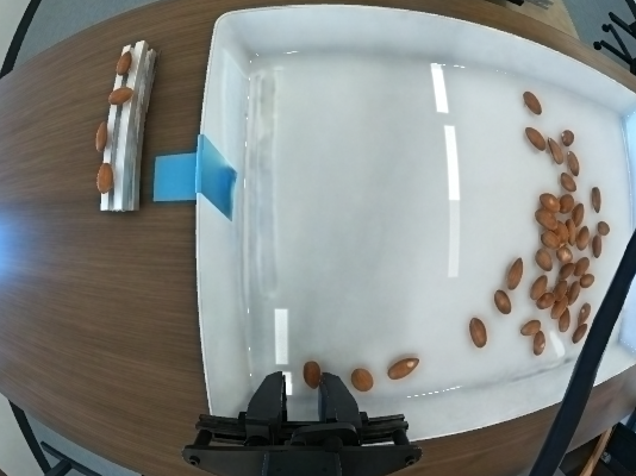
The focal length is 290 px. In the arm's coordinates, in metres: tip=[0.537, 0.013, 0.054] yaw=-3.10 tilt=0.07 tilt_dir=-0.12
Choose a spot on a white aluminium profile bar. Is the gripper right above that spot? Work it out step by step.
White aluminium profile bar: pixel (136, 117)
Going straight down, the gripper lands at: (304, 377)
Gap right in the image ≈ -0.114 m
Gap up in the image ≈ 0.172 m
Image right, in the arm's axes = (cos(yaw), sin(yaw)) = (cos(-3.10), sin(-3.10)) = (-0.999, -0.042)
Image up, in the arm's axes = (-sin(yaw), cos(yaw)) = (0.042, -0.999)
Move = gap right × image right + gap up × image up = -0.114 × (-0.999, -0.042) + 0.172 × (0.042, -0.999) = (0.121, -0.167) m
New position = tip + move = (0.537, 0.013) + (0.121, -0.167) = (0.658, -0.154) m
Distance to move = √(0.121² + (-0.167)²) = 0.206 m
Lined up (within 0.02 m)? 0.206 ≥ 0.02, so no
